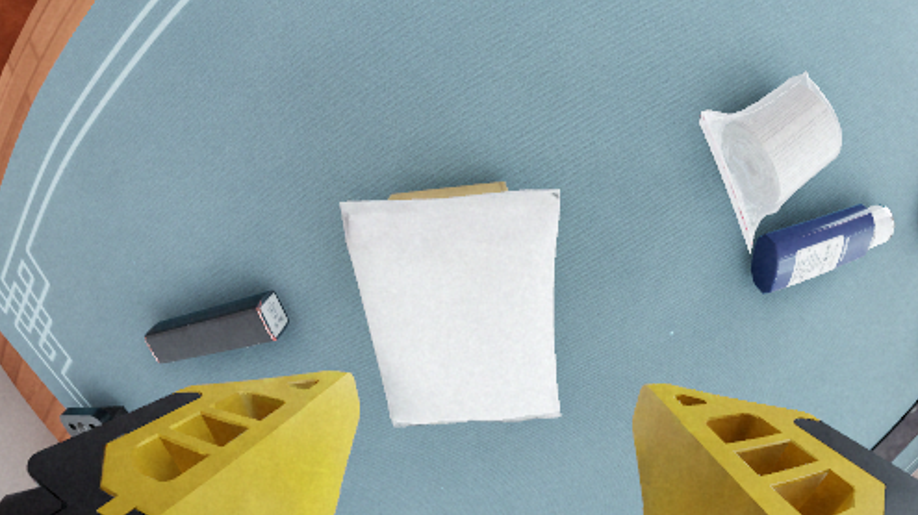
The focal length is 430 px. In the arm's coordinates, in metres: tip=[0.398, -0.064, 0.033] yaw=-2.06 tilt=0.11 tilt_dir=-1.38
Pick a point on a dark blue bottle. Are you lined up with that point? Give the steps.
Dark blue bottle: pixel (800, 254)
Going straight down, the gripper lands at: (490, 350)
Offset right in the picture ≈ 0.135 m
Offset up in the picture ≈ 0.005 m
Picture right, in the arm's axes = (cos(yaw), sin(yaw)) = (cos(-2.06), sin(-2.06)) = (-0.470, -0.883)
Picture up, in the arm's axes = (-sin(yaw), cos(yaw)) = (0.883, -0.470)
Move = offset right × picture right + offset up × picture up = 0.135 × (-0.470, -0.883) + 0.005 × (0.883, -0.470) = (-0.059, -0.122) m
New position = tip + move = (0.398, -0.064) + (-0.059, -0.122) = (0.339, -0.186) m
Distance to move = √((-0.059)² + (-0.122)²) = 0.136 m
Lined up (within 0.02 m)? 0.136 ≥ 0.02, so no
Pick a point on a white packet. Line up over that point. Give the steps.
White packet: pixel (429, 304)
Going straight down, the gripper lands at: (490, 350)
Offset right in the picture ≈ -0.015 m
Offset up in the picture ≈ 0.013 m
Picture right, in the arm's axes = (cos(yaw), sin(yaw)) = (cos(-2.06), sin(-2.06)) = (-0.470, -0.883)
Picture up, in the arm's axes = (-sin(yaw), cos(yaw)) = (0.883, -0.470)
Move = offset right × picture right + offset up × picture up = -0.015 × (-0.470, -0.883) + 0.013 × (0.883, -0.470) = (0.019, 0.007) m
New position = tip + move = (0.398, -0.064) + (0.019, 0.007) = (0.417, -0.057) m
Distance to move = √(0.019² + 0.007²) = 0.02025 m
Lined up to begin with (within 0.02 m)? 0.02025 ≥ 0.02, so no
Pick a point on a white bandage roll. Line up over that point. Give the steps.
White bandage roll: pixel (779, 156)
Going straight down, the gripper lands at: (490, 350)
Offset right in the picture ≈ 0.101 m
Offset up in the picture ≈ 0.049 m
Picture right, in the arm's axes = (cos(yaw), sin(yaw)) = (cos(-2.06), sin(-2.06)) = (-0.470, -0.883)
Picture up, in the arm's axes = (-sin(yaw), cos(yaw)) = (0.883, -0.470)
Move = offset right × picture right + offset up × picture up = 0.101 × (-0.470, -0.883) + 0.049 × (0.883, -0.470) = (-0.004, -0.112) m
New position = tip + move = (0.398, -0.064) + (-0.004, -0.112) = (0.394, -0.176) m
Distance to move = √((-0.004)² + (-0.112)²) = 0.112 m
Lined up to begin with (within 0.02 m)? 0.112 ≥ 0.02, so no
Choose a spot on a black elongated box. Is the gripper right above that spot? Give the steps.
Black elongated box: pixel (262, 326)
Going straight down, the gripper lands at: (490, 350)
Offset right in the picture ≈ -0.092 m
Offset up in the picture ≈ -0.027 m (measured in the arm's xy plane; from this camera angle, the point appears above the landing spot)
Picture right, in the arm's axes = (cos(yaw), sin(yaw)) = (cos(-2.06), sin(-2.06)) = (-0.470, -0.883)
Picture up, in the arm's axes = (-sin(yaw), cos(yaw)) = (0.883, -0.470)
Move = offset right × picture right + offset up × picture up = -0.092 × (-0.470, -0.883) + (-0.027) × (0.883, -0.470) = (0.019, 0.094) m
New position = tip + move = (0.398, -0.064) + (0.019, 0.094) = (0.417, 0.030) m
Distance to move = √(0.019² + 0.094²) = 0.096 m
Lined up (within 0.02 m)? 0.096 ≥ 0.02, so no
